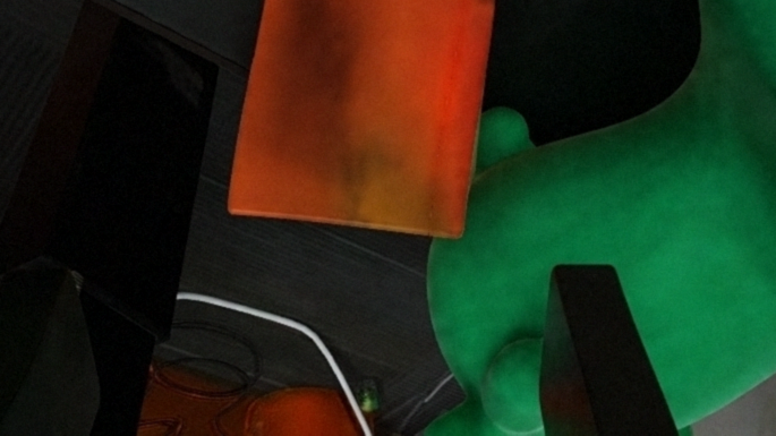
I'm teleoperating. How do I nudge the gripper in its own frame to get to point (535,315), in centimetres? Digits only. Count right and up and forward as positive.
[+3.3, -2.9, +3.4]
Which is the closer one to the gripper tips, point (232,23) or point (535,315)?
point (535,315)
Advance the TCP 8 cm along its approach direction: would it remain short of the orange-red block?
No
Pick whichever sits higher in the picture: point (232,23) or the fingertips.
Point (232,23)
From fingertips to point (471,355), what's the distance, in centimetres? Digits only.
6.0
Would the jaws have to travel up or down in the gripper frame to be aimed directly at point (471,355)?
down
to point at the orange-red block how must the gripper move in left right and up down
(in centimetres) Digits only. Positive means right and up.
[+0.8, +0.9]
